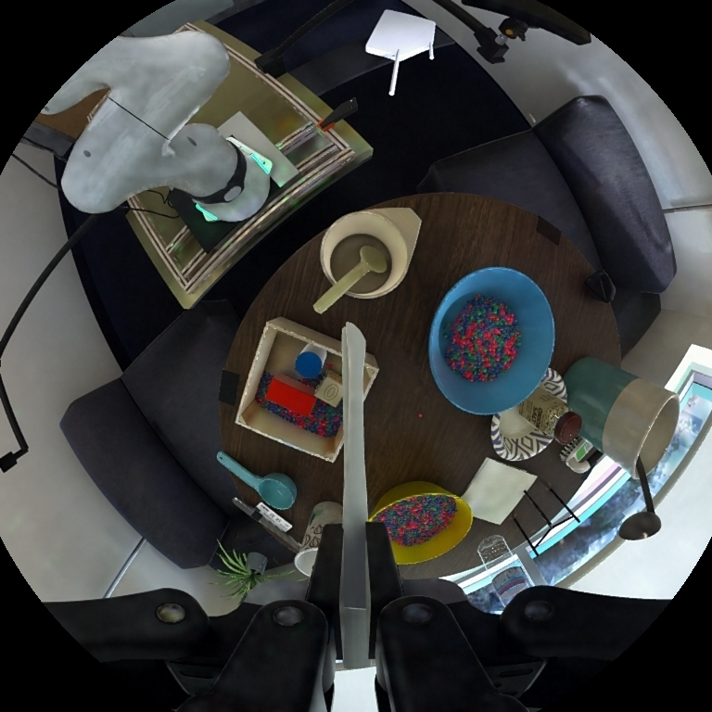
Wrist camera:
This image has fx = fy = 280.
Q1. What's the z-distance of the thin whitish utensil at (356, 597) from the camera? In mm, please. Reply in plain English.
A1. The thin whitish utensil at (356, 597) has a depth from the camera of 50 mm.

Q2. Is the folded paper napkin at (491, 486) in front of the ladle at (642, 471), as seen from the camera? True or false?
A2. false

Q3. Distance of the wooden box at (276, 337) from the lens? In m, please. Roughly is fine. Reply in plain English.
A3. The wooden box at (276, 337) sits 0.34 m from the camera.

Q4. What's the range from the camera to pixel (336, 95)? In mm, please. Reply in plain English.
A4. The z-distance from the camera to pixel (336, 95) is 1064 mm.

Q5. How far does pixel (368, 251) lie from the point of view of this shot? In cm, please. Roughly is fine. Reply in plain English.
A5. The range from the camera to pixel (368, 251) is 30 cm.

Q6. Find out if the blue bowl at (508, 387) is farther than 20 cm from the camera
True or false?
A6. true

